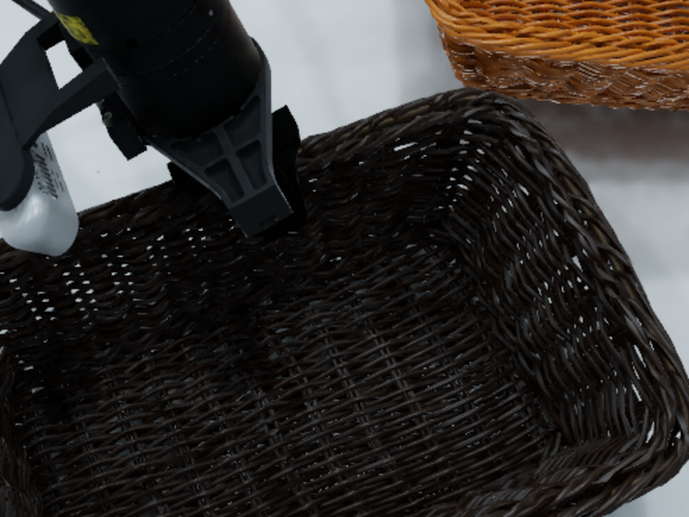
How far does the camera sit from point (665, 338)? In centimetres, please.
Answer:
49.2 cm
Say the depth of point (597, 373). In centimetres, please.
Answer:
52.4 cm
Which lies at a shorter distance from the camera: point (584, 158) or point (87, 330)?
Answer:
point (87, 330)
Depth to point (601, 224), please. In centimetres, please.
Answer:
51.2 cm
Checking: how far is point (501, 348) from my camera right now? In centimetres, please.
Answer:
57.9 cm
Estimate, in the real 3D scene, the distance from point (597, 373) to point (584, 158). In centimetres, please.
Answer:
17.0 cm
Give me the depth of point (417, 83). In centimetres, please.
Answer:
67.5 cm
